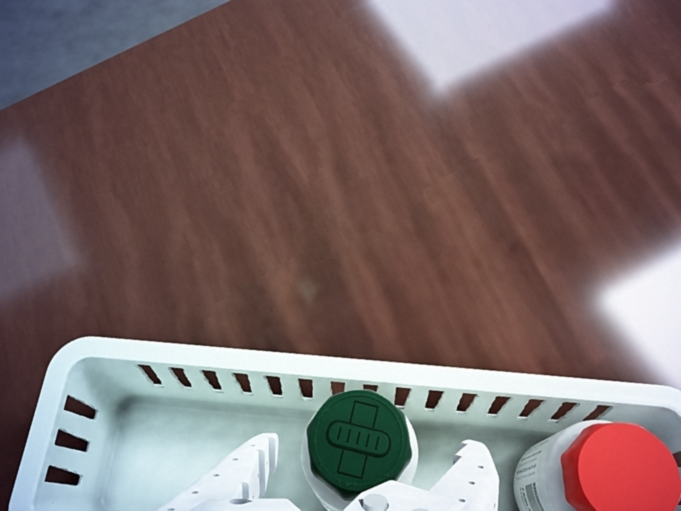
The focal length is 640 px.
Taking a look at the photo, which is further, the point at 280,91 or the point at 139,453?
the point at 280,91

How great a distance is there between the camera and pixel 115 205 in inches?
14.19

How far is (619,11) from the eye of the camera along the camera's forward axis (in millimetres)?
415

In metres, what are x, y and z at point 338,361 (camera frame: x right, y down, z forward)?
(-0.001, 0.044, 0.265)

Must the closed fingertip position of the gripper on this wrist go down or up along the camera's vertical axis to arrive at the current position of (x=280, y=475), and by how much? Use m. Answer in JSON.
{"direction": "down", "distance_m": 0.043}

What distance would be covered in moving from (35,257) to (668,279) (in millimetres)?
337

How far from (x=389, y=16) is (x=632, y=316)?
236mm

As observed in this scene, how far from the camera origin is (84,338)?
270 mm

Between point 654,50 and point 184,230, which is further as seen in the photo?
point 654,50

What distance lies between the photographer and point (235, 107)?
15.25 inches

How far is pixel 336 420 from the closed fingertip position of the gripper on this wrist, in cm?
2.5

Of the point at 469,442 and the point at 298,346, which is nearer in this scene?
the point at 469,442

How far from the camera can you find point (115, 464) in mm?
300

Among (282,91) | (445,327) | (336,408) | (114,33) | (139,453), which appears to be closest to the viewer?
(336,408)

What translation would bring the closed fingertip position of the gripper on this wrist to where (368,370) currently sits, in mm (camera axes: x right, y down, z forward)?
(15, -11, 59)

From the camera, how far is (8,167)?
1.220 ft

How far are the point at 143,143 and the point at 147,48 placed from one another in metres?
0.072

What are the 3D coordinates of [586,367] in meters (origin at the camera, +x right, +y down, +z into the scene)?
(0.122, 0.056, 0.319)

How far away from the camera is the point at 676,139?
374 mm

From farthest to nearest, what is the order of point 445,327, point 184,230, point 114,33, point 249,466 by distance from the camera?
point 114,33, point 184,230, point 445,327, point 249,466

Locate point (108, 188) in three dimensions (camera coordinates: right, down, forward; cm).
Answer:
(-13.1, -3.8, 36.5)

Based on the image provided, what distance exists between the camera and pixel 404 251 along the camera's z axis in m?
0.347

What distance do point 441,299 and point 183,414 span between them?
5.55 inches

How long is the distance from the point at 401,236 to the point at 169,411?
0.490ft

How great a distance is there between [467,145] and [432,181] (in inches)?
1.28

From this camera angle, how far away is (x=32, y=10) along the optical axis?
1.479 metres

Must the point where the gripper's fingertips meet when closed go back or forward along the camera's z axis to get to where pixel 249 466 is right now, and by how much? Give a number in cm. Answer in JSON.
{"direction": "back", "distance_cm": 3.2}
